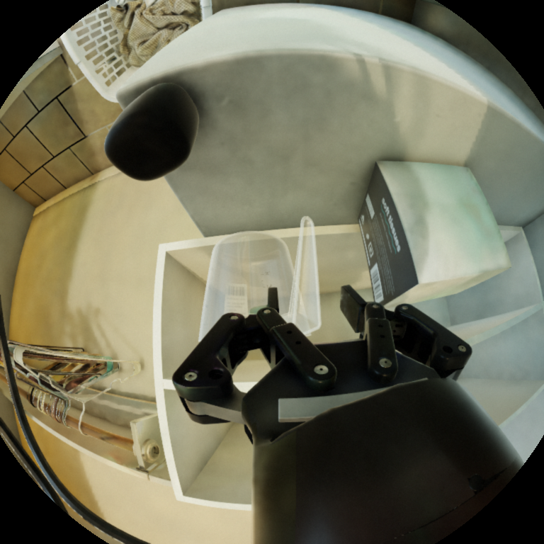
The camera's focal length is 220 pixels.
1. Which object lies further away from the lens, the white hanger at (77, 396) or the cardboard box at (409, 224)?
white hanger
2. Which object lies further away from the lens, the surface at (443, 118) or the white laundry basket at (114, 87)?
white laundry basket at (114, 87)
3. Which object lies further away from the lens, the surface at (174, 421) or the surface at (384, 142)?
surface at (174, 421)
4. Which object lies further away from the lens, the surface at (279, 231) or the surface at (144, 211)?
surface at (144, 211)
